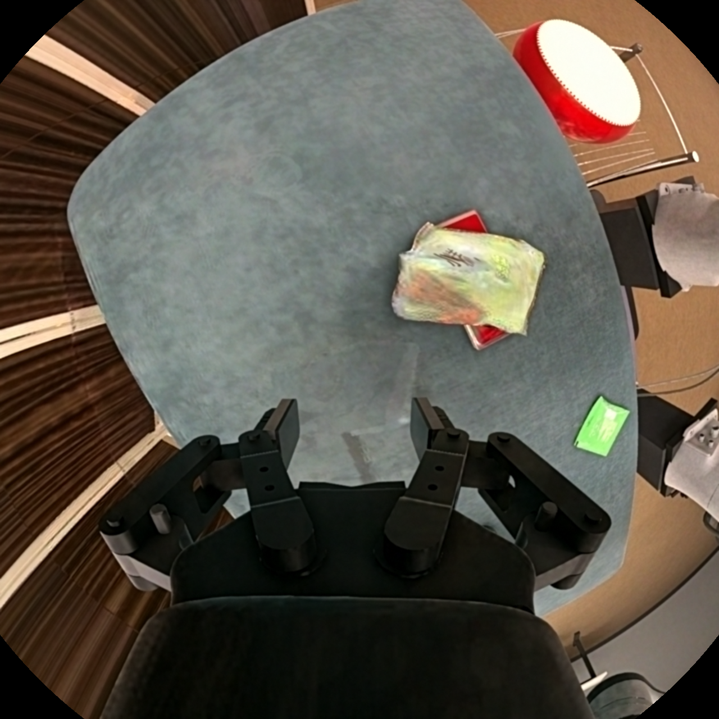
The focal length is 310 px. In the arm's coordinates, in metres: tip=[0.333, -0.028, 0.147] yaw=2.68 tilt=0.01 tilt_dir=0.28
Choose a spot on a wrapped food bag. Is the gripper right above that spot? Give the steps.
Wrapped food bag: at (427, 292)
Where the gripper would land: (358, 334)
Error right in the image: about 0.072 m
Error up in the image: about 0.051 m
Image right, in the arm's axes = (cos(yaw), sin(yaw)) = (cos(2.68), sin(2.68)) = (-0.895, 0.445)
Image up, in the arm's axes = (-sin(yaw), cos(yaw)) = (-0.445, -0.895)
Move = error right * image right + error up * image up = 0.072 * (-0.895, 0.445) + 0.051 * (-0.445, -0.895) = (-0.087, -0.014) m
New position = tip + move = (0.333, -0.028) + (-0.087, -0.014) = (0.246, -0.042) m
Length of the move = sqrt((-0.087)^2 + (-0.014)^2) = 0.088 m
Lined up (within 0.02 m)? 0.088 >= 0.02, so no
